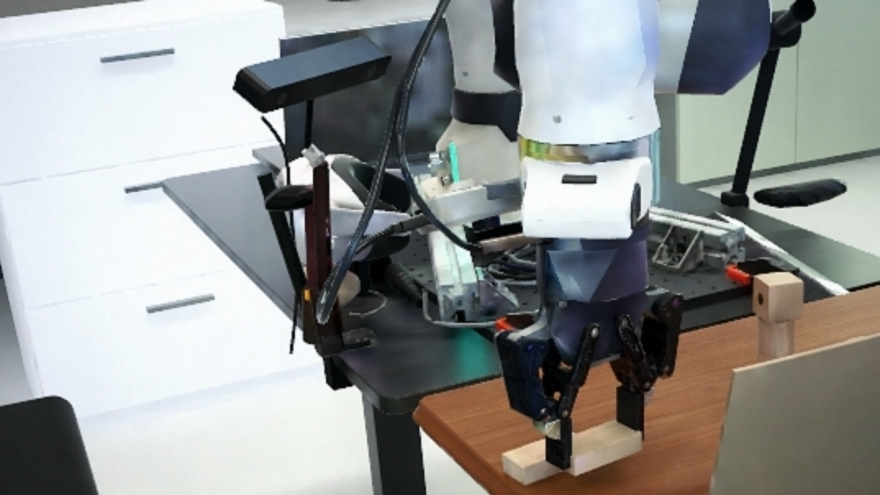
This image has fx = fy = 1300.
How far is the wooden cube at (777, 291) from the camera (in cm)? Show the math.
Physical size ≈ 3.9 cm
Edge pixels: (777, 272), (777, 320)
Apparent size = 320 − 272 = 48 px
Distance from the camera = focal length × physical size / apparent size = 1300 × 3.9 / 48 = 105.6 cm
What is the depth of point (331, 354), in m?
1.243
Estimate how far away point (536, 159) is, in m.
0.792
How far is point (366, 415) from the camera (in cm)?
217.5
